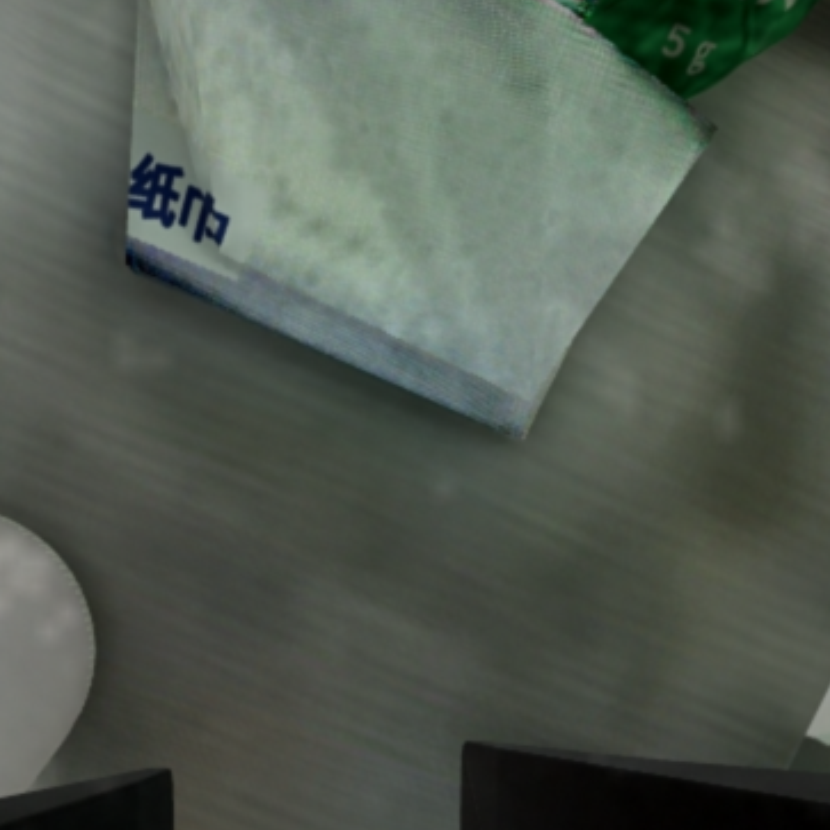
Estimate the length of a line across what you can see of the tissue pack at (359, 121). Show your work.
True span ≈ 14.1 cm
Edge pixels: (137, 24), (637, 242)
Span in the image = √((637 - 137)² + (242 - 24)²) = 545 px
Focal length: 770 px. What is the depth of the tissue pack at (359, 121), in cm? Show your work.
Distance from the camera = focal length · true span / span in the image = 770 · 14.1 / 545 = 19.9 cm
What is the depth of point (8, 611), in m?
0.169
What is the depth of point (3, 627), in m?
0.163
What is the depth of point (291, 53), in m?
0.177
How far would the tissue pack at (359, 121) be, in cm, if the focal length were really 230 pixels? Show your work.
Distance from the camera = focal length · true span / span in the image = 230 · 14.1 / 545 = 6.0 cm
